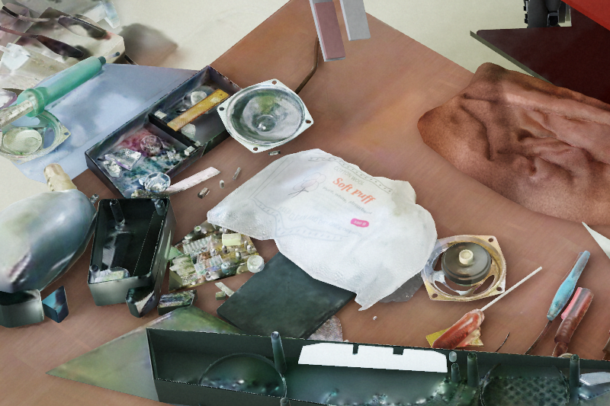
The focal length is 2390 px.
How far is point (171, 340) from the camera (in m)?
2.24
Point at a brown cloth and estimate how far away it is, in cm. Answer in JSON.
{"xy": [554, 174], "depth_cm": 237.0}
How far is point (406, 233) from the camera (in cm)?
230.4
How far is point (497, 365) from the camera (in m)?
2.23
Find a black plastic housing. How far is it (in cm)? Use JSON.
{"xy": [547, 404], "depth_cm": 220.4}
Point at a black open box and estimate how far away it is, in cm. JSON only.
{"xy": [128, 238], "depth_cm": 235.8}
